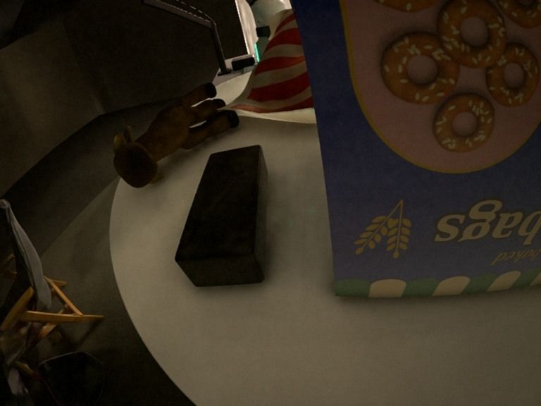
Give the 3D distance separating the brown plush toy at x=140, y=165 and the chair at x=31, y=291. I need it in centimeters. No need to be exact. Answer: Around 142 centimeters.
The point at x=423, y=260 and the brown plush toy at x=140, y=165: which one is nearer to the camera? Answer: The point at x=423, y=260.
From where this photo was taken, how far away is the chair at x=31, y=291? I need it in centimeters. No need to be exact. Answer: Around 87 centimeters.
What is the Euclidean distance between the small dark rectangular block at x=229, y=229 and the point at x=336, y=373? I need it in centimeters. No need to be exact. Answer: Around 10 centimeters.
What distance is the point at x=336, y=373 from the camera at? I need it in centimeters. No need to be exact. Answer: Around 10 centimeters.
